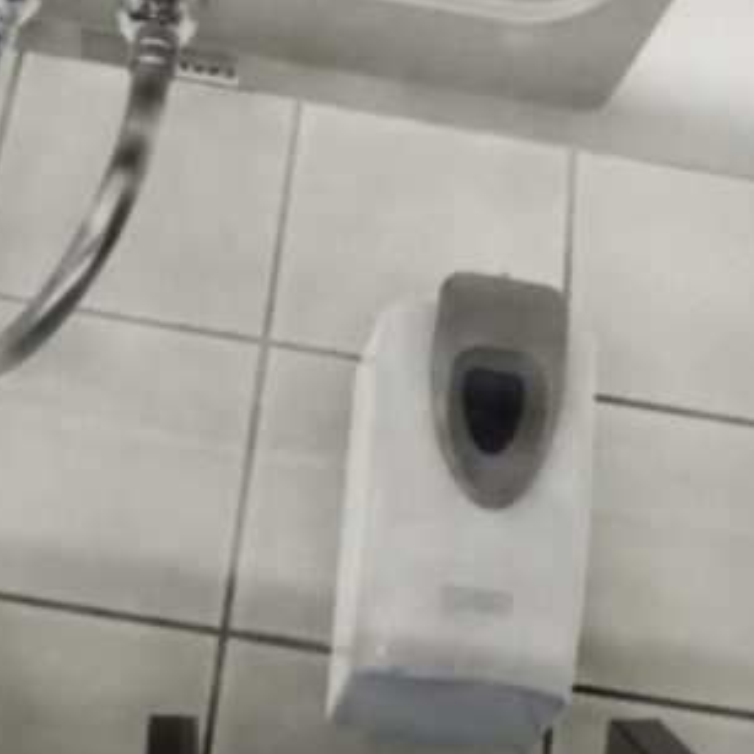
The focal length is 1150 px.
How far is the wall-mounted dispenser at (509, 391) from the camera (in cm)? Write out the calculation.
Physical size: about 7.7 cm
Opposite edges: (430, 388), (564, 394)
Size in the image = sqrt((564 - 430)^2 + (394 - 388)^2) = 134 px
Depth = focal length * physical size / size in the image = 1150 * 7.7 / 134 = 66.1 cm
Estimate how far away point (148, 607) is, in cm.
69.9
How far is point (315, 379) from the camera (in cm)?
76.0
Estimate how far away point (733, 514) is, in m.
0.754
